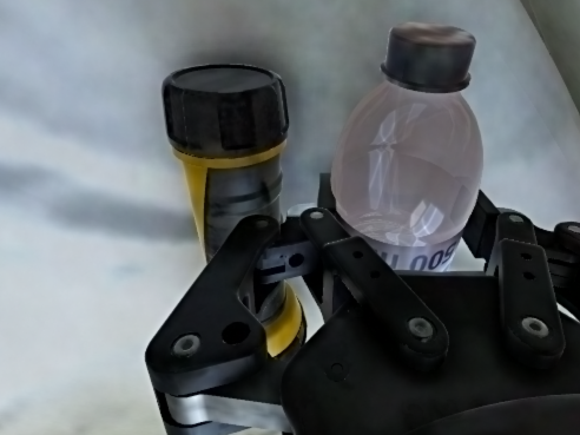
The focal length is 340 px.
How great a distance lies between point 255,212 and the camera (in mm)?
160

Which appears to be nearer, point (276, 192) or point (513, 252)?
point (513, 252)

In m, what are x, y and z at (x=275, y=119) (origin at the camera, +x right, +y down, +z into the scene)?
(-0.005, -0.040, 0.136)

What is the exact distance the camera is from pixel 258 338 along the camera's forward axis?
0.079m

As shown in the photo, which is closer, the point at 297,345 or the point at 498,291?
the point at 498,291

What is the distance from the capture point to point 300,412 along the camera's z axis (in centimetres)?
6.8

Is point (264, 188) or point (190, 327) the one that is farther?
point (264, 188)

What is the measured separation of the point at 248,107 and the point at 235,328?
7.9 centimetres

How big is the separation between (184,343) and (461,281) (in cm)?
7.2

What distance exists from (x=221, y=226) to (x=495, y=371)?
0.399ft

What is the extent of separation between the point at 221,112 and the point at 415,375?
103mm

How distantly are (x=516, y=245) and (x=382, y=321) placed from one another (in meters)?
0.051

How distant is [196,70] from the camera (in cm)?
15.1

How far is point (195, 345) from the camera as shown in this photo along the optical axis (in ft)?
0.255

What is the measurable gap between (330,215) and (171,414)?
0.226ft

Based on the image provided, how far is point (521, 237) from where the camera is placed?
4.09 inches

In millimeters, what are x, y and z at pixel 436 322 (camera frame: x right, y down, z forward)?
(32, 23, 74)

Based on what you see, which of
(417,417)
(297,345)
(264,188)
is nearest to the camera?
(417,417)

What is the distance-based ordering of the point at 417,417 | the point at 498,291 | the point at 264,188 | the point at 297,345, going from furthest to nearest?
the point at 297,345, the point at 264,188, the point at 498,291, the point at 417,417

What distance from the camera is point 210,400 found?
0.079 meters

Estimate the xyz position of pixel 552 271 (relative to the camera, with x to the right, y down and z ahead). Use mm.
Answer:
(94, 19, 113)

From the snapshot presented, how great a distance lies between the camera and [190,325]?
83 mm

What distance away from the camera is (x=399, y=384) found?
0.069 metres
